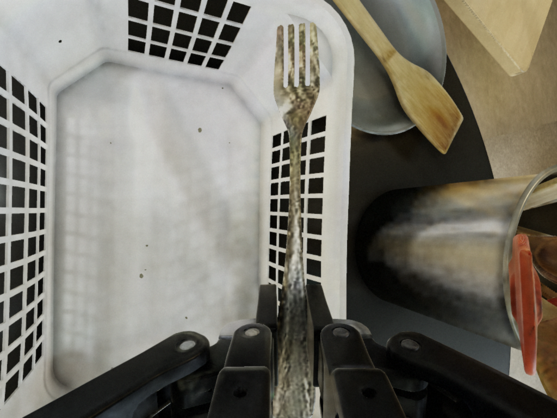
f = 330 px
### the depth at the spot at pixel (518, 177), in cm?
Looks like 24.3 centimetres.

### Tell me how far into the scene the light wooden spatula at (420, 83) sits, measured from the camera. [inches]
Somewhere near 13.9 inches.

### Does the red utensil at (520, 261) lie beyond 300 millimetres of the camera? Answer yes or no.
no

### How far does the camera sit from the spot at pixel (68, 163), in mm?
239 millimetres, roughly.

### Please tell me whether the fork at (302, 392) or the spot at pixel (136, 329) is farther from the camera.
The farther one is the spot at pixel (136, 329).

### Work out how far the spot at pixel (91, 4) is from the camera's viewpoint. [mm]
189 millimetres, roughly.

